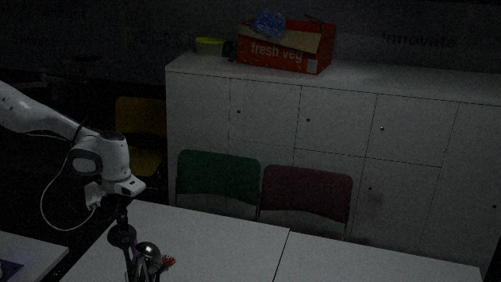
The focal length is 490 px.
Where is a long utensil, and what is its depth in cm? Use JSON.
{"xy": [141, 257], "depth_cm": 141.7}
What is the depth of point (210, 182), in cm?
278.7
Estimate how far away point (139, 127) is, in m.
3.44
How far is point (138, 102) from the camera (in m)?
3.35
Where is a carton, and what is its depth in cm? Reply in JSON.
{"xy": [309, 52], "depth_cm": 262.4}
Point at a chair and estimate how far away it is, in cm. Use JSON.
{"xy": [296, 195], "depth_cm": 262.5}
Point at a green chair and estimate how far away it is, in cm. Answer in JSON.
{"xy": [240, 183], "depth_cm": 271.9}
